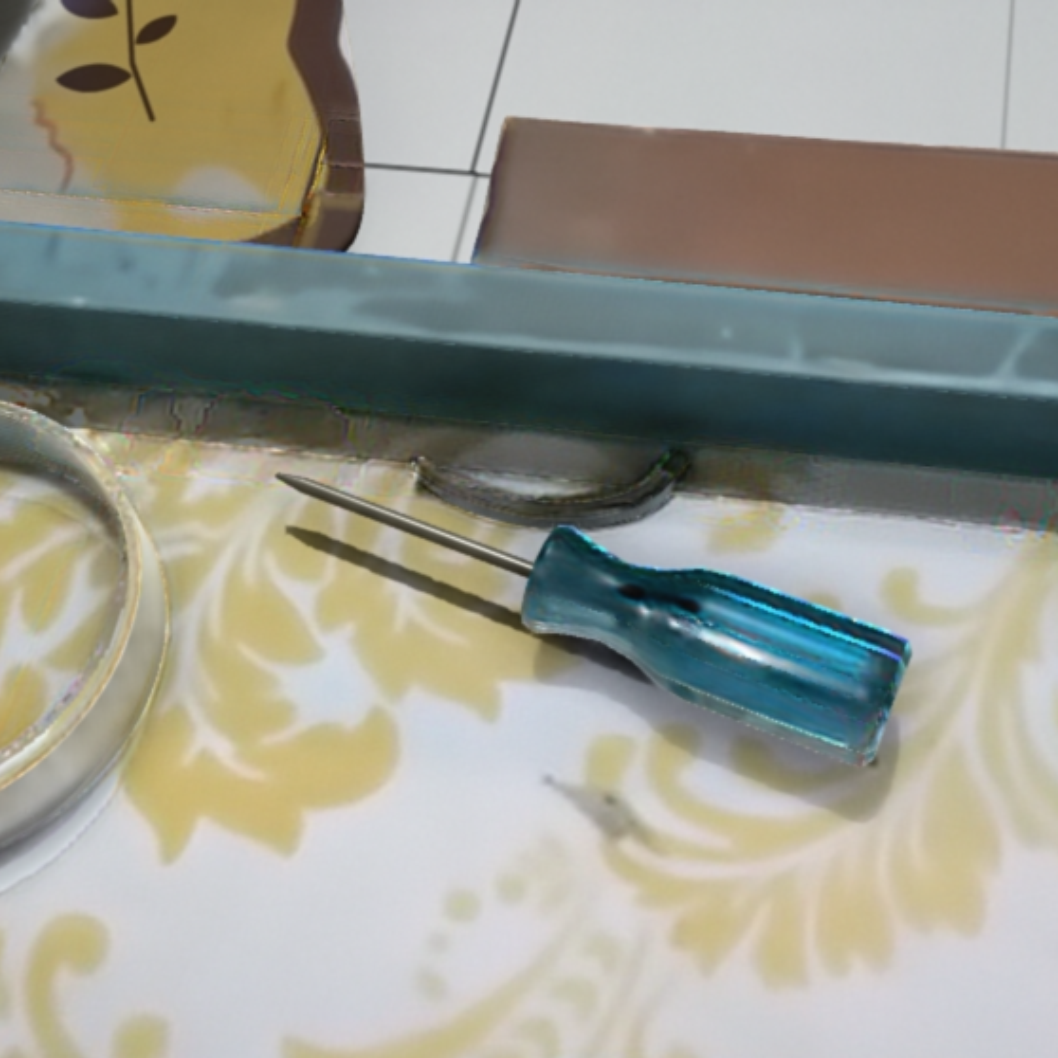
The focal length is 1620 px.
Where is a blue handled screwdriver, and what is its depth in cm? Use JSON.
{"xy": [732, 674], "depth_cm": 24.6}
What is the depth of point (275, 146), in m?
0.956
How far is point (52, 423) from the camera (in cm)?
27.7
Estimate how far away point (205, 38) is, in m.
1.003
